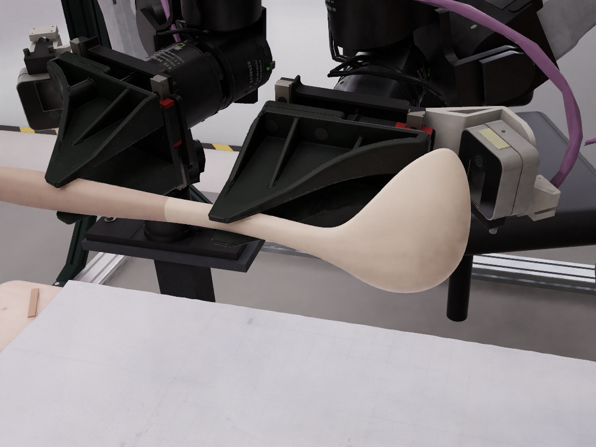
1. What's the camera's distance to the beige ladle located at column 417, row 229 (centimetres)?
32.8 cm.
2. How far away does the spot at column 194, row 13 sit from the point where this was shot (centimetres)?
46.0 cm.
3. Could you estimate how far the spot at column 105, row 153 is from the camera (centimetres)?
39.2 cm.
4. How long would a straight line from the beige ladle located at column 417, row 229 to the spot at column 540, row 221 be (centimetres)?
92.8 cm.
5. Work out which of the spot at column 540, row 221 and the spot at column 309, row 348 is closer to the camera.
The spot at column 309, row 348.
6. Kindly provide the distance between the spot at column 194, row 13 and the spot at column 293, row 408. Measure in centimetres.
35.7 cm.
